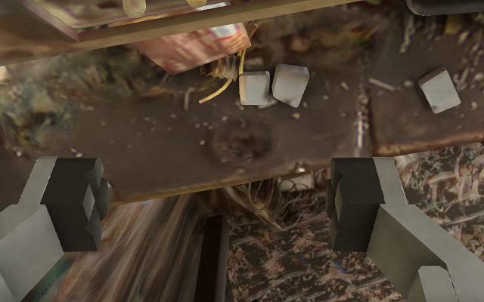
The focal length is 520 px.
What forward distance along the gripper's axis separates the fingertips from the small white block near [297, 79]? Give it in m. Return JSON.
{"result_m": 0.142}
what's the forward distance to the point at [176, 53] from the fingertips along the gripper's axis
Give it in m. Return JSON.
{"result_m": 0.113}
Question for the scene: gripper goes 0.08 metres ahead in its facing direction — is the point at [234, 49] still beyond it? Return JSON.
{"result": true}
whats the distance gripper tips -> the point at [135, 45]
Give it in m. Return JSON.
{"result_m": 0.105}
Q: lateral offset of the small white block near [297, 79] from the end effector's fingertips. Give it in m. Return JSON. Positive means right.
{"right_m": 0.037}
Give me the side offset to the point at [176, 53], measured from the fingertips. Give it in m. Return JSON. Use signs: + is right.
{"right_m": -0.024}
